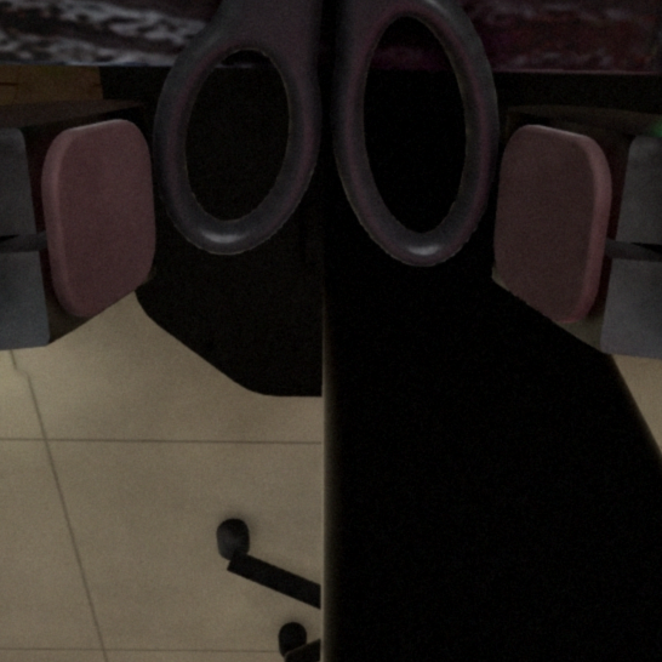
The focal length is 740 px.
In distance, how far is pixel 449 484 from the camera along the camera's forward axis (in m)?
0.28

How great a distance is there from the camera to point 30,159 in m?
0.10

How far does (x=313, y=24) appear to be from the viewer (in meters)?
0.12

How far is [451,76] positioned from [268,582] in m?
0.94

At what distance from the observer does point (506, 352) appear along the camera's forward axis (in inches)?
13.78

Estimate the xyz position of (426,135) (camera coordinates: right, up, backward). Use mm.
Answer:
(74, 152, -573)

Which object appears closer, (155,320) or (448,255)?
(448,255)

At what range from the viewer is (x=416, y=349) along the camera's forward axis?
35.0cm

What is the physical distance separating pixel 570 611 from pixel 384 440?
94mm

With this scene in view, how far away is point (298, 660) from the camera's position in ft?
4.70

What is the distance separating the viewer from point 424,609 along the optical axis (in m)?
0.24

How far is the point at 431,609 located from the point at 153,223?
0.16m

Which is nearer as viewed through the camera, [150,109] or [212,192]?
[150,109]

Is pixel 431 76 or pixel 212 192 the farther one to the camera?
pixel 212 192

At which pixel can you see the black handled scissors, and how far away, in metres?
[286,0], 0.118 metres

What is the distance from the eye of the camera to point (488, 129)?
0.13m

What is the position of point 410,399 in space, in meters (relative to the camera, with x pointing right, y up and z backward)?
(0.034, -0.029, -0.322)

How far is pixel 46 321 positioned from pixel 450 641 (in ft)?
0.56
